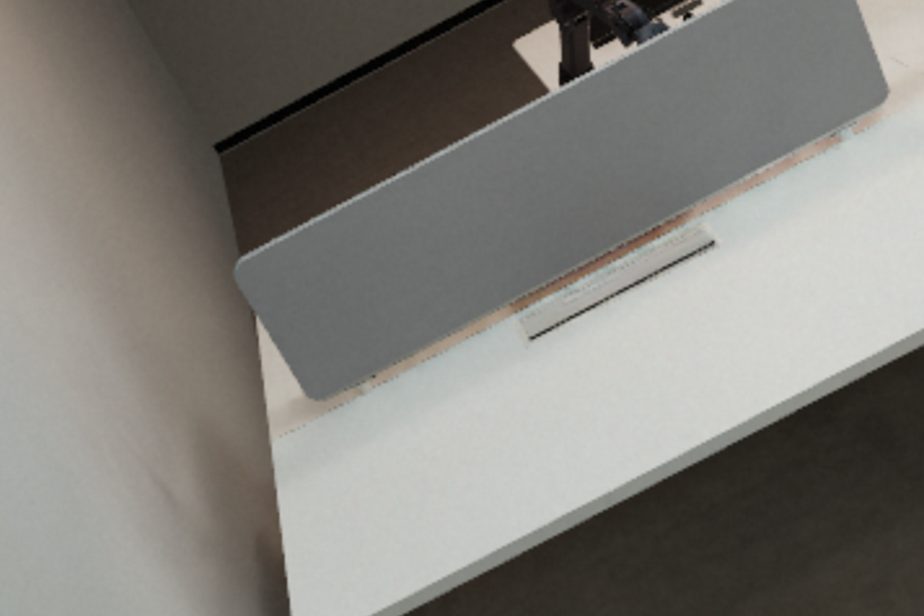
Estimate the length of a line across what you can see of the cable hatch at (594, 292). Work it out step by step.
Actual span ≈ 36.7 cm
Edges: (525, 329), (706, 233)
Apparent span = √((706 − 525)² + (329 − 233)²) = 205 px
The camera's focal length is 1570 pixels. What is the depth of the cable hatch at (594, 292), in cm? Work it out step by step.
Depth = focal length × actual span / apparent span = 1570 × 36.7 / 205 = 281.1 cm
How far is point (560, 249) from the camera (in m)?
2.86
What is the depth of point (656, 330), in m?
2.60
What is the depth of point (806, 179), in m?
2.81
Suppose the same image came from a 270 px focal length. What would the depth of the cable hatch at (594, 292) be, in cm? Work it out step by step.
Depth = focal length × actual span / apparent span = 270 × 36.7 / 205 = 48.3 cm
